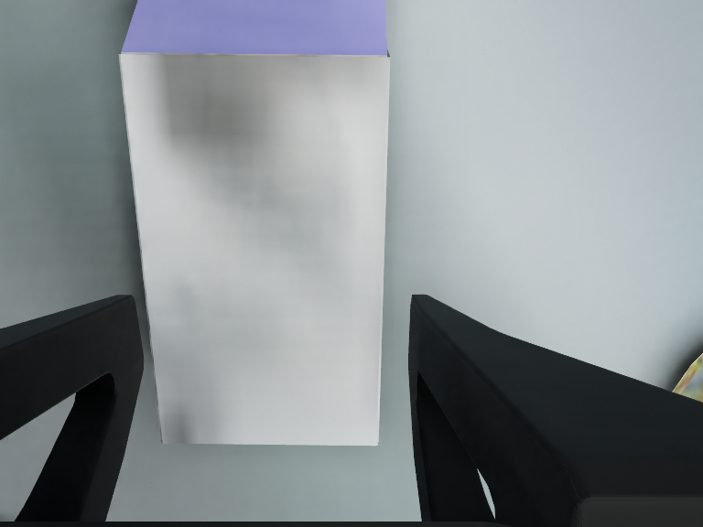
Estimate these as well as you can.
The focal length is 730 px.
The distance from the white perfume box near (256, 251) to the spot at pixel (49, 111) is 0.066 m.
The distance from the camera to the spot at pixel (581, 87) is 0.172 m.
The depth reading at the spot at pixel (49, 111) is 0.175 m.
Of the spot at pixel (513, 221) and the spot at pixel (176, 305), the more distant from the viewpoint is the spot at pixel (513, 221).
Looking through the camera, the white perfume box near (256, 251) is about 0.153 m away.
